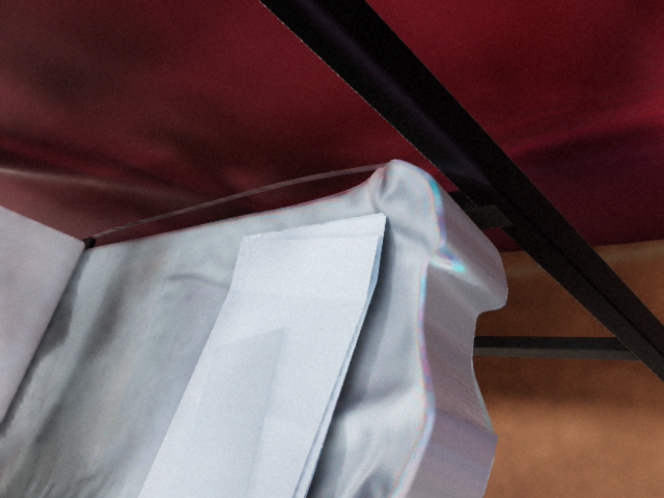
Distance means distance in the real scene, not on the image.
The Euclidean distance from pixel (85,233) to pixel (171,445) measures 103.7 centimeters.
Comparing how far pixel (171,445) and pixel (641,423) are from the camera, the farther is pixel (641,423).
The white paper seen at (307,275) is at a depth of 53.3 centimeters.
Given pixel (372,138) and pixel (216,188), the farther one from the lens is pixel (216,188).
